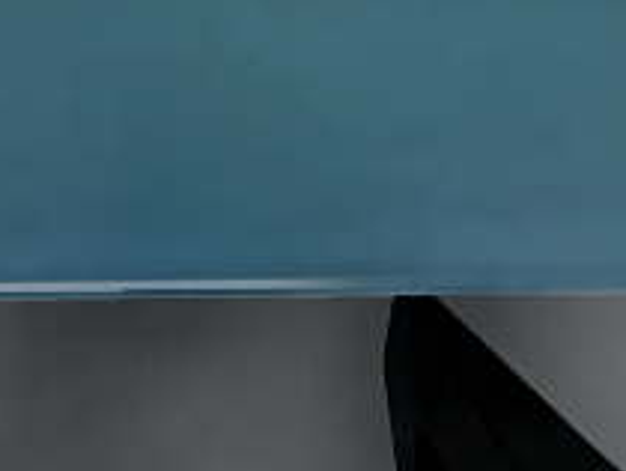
> Work out how far the spot at pixel (281,61) is from the camera's viewpoint.
4.2 cm
> Checking: how far is the spot at pixel (558,174) from my camera right now?
4.4 cm
> Taking depth into account, what's the distance between the spot at pixel (547,43) and the spot at pixel (558,174)?
0.8 cm
> I want to know how far the spot at pixel (496,198) is from the camera.
4.3 cm
> Next, the distance between the spot at pixel (132,171) and the spot at pixel (138,25).
0.8 cm
> If I'm looking through this camera, how far away is the spot at pixel (547,43)?
4.4 cm
